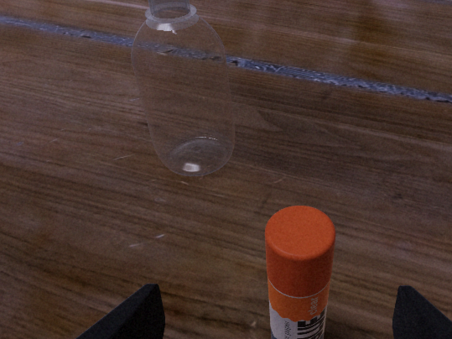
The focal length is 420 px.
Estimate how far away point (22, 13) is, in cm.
56.6
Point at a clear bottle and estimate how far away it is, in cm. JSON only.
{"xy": [190, 117], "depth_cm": 28.8}
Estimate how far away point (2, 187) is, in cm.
32.3
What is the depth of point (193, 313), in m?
0.25
